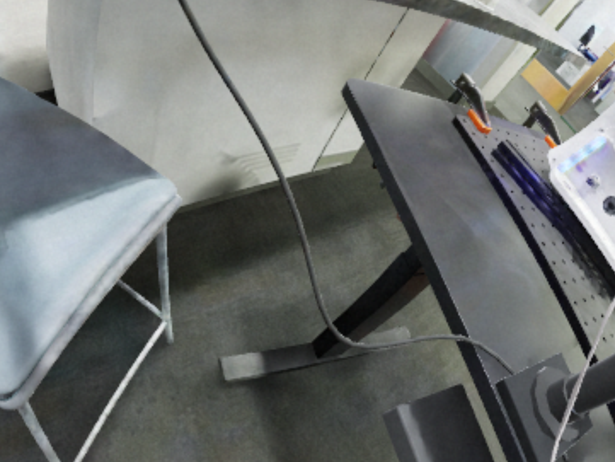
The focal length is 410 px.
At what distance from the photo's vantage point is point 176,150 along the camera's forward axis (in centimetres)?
98.9

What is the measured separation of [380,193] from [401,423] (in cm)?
145.4

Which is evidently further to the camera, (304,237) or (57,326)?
(57,326)

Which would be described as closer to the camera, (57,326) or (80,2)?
(57,326)

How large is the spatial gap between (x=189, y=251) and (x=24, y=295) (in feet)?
2.73

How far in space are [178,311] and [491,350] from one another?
98.4 centimetres

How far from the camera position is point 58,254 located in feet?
1.50

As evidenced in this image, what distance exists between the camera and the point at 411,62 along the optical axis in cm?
123.2

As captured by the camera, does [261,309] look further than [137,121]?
Yes

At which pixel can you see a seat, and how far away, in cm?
[50, 213], 49.2 cm

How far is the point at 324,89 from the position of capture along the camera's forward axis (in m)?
1.13

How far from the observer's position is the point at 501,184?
439 millimetres

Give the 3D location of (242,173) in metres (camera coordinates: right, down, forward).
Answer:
(-0.203, -0.181, 1.250)

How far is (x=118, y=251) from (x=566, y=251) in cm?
53.2

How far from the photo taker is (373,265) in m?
1.49

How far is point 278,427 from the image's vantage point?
39.71 inches

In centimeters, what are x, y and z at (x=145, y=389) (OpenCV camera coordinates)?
(-43.1, 39.9, 94.4)

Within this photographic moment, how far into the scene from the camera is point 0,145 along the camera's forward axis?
51.7 cm
